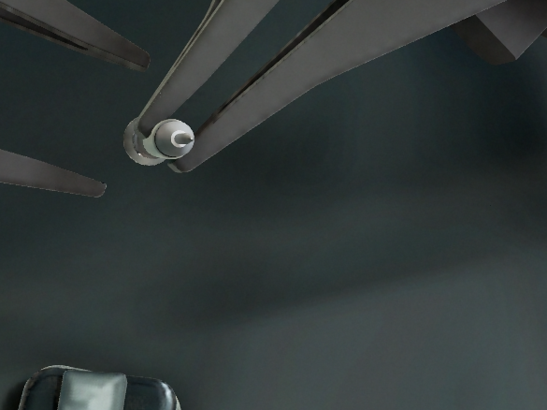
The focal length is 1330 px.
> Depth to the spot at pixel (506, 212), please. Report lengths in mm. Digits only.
433
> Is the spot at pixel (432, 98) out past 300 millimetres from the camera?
Yes.
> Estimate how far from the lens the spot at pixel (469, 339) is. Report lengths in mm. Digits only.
395
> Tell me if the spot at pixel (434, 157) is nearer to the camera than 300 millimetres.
No.
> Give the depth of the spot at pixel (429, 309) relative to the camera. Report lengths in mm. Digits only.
401
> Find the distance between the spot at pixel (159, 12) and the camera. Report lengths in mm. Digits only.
513
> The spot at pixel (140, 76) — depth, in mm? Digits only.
494
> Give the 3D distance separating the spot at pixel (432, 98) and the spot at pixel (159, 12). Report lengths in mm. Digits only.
111
